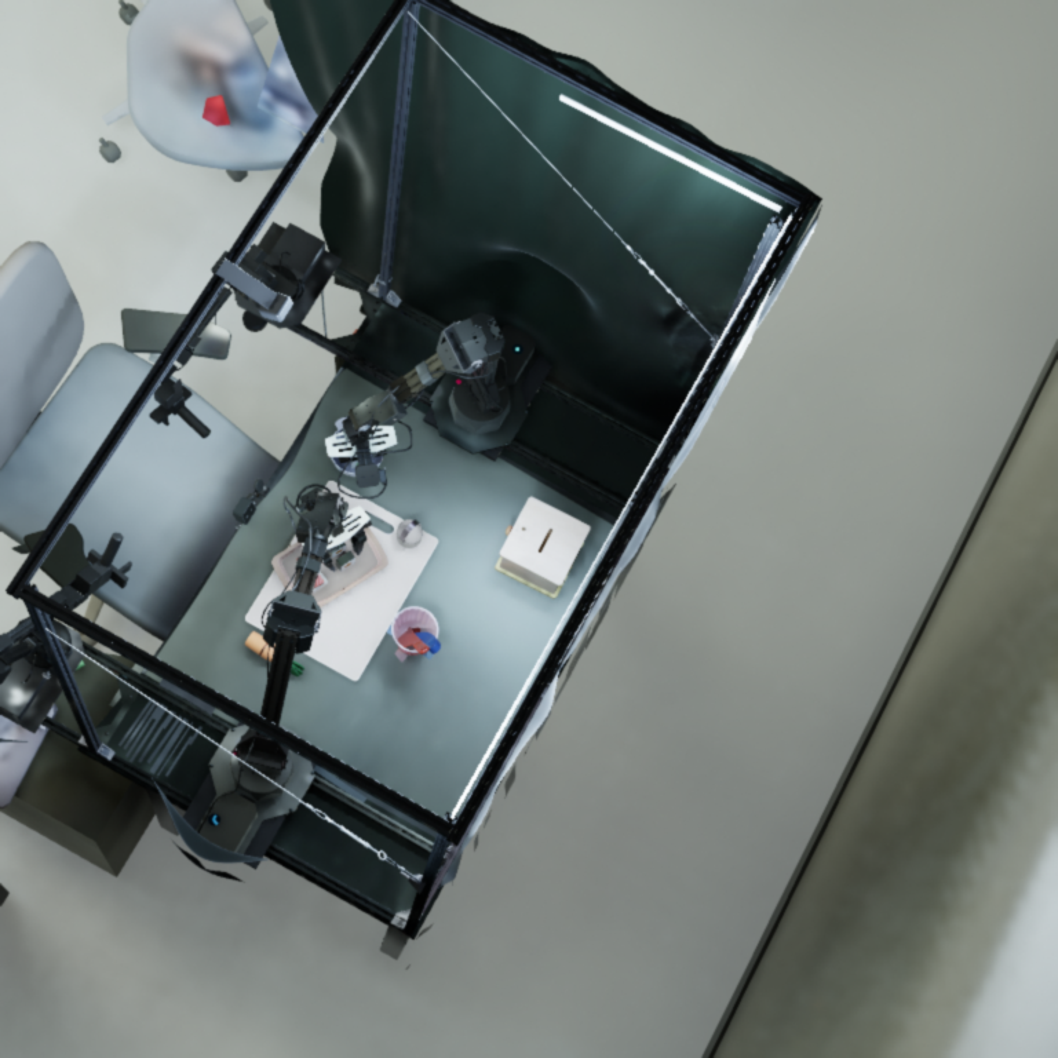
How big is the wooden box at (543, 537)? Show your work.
Actual size ~ 18.3 cm
Opposite edges: (521, 582), (558, 509)
Size in pixels = sqrt((558 - 521)**2 + (582 - 509)**2) = 82 px
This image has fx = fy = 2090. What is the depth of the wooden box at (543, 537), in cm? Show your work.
Distance = focal length * actual size / size in pixels = 2090 * 18.3 / 82 = 466.4 cm
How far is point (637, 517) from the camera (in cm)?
325.1
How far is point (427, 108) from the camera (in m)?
3.899
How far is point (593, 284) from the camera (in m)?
4.152
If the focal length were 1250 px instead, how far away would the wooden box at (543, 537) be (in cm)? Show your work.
Distance = focal length * actual size / size in pixels = 1250 * 18.3 / 82 = 279.0 cm
